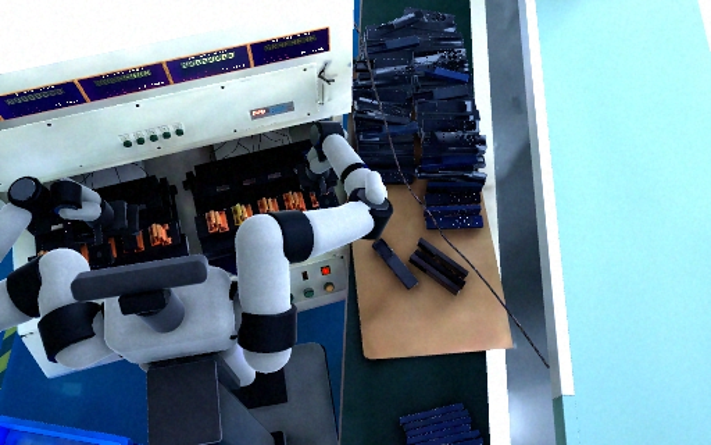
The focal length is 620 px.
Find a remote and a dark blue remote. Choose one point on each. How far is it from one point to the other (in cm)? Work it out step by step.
Remote: at (456, 162), depth ≈ 166.1 cm
Dark blue remote: at (428, 429), depth ≈ 141.9 cm
Offset across the image ≈ 64.2 cm
Depth offset = 166.1 − 141.9 = 24.2 cm
Straight-line distance = √(offset across the image² + depth offset²) = √(64.2² + 24.2²) = 68.6 cm
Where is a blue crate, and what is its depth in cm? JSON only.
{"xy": [38, 429], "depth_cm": 159.4}
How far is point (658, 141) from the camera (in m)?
1.257
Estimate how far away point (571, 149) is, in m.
1.245
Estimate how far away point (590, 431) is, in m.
1.018
